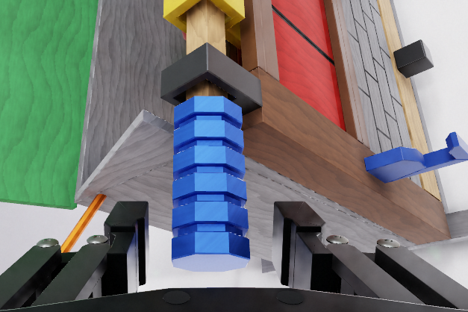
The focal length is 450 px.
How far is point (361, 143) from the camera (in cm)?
18.9
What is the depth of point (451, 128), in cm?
27.1
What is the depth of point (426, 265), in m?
0.08
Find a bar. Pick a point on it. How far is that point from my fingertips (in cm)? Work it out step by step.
Where the fingertips would meet: pixel (210, 233), depth ≈ 12.0 cm
Bar: pixel (202, 246), depth ≈ 10.4 cm
Forward = object depth - fingertip depth = 10.4 - 12.0 = -1.6 cm
Right of the fingertips ≈ -0.3 cm
Down from the fingertips ≈ 0.0 cm
Straight-line distance = √(forward² + right² + down²) = √((-1.6)² + (-0.3)² + 0.0²) = 1.6 cm
